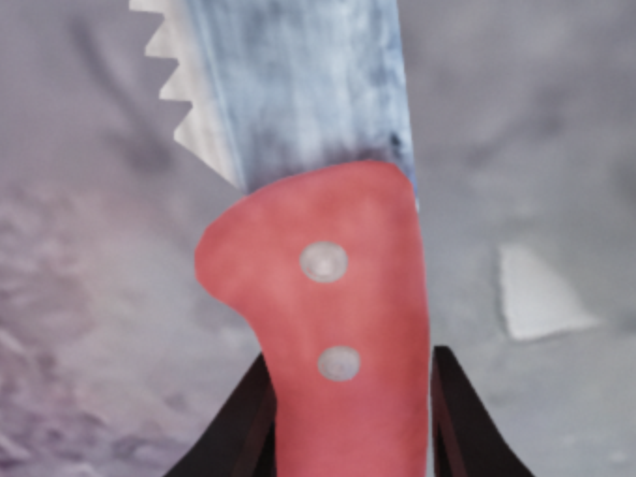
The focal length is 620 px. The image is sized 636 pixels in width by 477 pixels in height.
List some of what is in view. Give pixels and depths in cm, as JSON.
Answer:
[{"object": "hand saw", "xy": [289, 8], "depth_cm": 8.7}]

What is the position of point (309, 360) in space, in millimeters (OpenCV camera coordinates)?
(-1, 21, 107)

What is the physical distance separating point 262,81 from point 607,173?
11.7cm

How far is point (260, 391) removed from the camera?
11.1 centimetres

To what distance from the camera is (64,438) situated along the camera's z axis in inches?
9.05

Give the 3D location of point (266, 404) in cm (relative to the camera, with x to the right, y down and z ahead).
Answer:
(-0.9, 3.0, 11.3)

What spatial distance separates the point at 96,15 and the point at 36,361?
117 mm

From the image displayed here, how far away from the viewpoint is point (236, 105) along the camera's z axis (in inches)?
3.75

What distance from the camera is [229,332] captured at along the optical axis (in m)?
0.204

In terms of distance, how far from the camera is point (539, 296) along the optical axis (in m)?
0.187

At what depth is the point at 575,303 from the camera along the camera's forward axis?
0.615 feet

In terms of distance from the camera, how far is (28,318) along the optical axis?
8.19 inches

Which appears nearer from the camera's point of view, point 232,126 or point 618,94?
point 232,126

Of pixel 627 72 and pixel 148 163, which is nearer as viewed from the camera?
pixel 627 72

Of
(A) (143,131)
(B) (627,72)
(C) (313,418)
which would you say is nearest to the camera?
(C) (313,418)

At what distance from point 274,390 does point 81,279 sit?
0.337ft

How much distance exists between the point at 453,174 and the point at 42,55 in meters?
0.115

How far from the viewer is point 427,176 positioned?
173mm
